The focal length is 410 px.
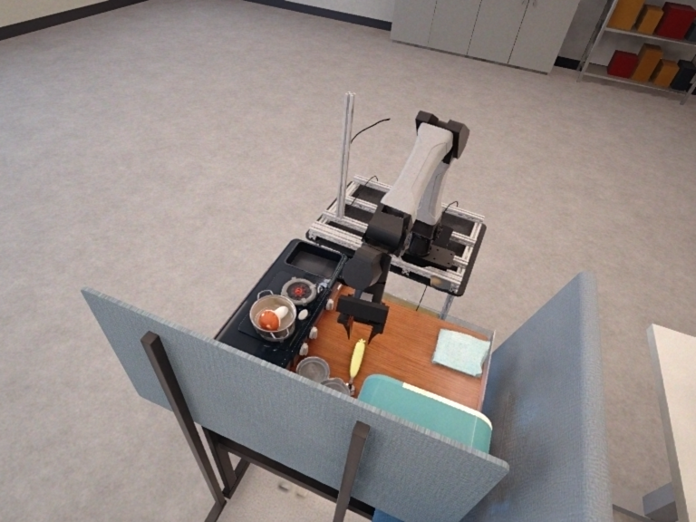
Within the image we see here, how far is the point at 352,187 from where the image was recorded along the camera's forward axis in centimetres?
143.0

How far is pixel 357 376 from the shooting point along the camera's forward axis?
88.3 cm

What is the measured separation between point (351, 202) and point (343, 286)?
1.249 feet

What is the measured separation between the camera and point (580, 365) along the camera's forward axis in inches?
27.82

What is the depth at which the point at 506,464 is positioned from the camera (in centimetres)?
53.3

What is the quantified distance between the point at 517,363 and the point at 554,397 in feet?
0.695

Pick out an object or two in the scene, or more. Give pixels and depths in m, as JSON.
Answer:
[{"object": "light teal folded towel", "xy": [461, 346], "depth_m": 0.949}, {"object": "metal pot", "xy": [265, 301], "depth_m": 0.908}, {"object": "small spoon", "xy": [354, 367], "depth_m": 0.882}]

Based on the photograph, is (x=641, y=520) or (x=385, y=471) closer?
(x=385, y=471)

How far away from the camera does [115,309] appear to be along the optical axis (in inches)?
26.58

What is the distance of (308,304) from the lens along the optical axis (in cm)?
95.3

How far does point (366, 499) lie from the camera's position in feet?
2.630

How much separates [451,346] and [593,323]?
29.5 centimetres

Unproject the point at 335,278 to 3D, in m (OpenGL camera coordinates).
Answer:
(-0.031, -0.044, -1.027)

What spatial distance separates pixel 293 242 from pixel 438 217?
38.5cm

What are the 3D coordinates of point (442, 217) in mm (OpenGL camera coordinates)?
(316, 144, -1371)

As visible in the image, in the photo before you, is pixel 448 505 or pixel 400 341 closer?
pixel 448 505

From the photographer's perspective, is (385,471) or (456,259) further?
(456,259)

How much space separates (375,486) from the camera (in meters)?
0.738
